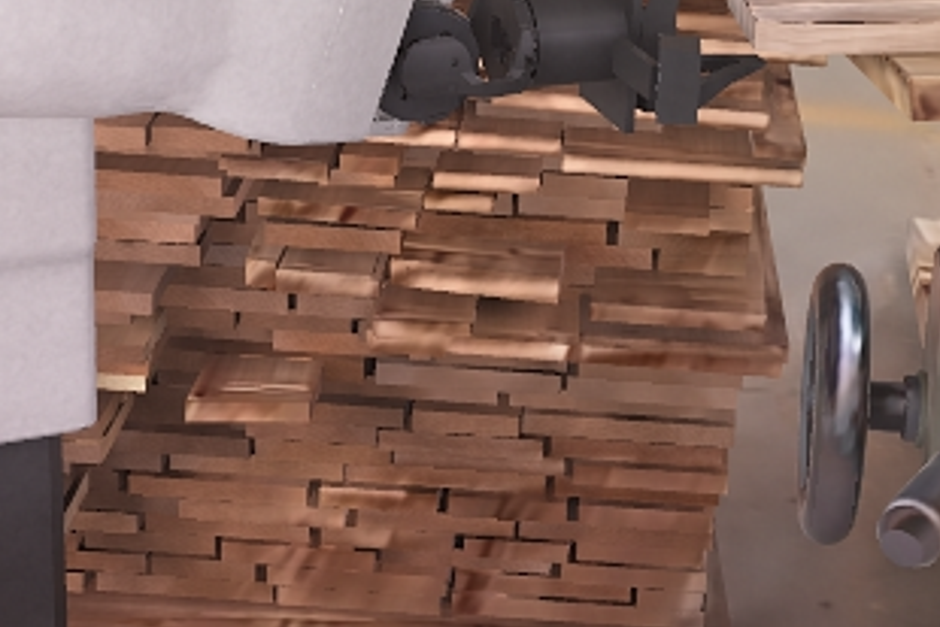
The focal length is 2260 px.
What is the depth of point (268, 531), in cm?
217.3
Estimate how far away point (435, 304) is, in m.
2.030
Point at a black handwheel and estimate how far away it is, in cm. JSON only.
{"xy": [841, 343], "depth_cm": 110.6}
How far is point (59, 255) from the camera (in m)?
1.328
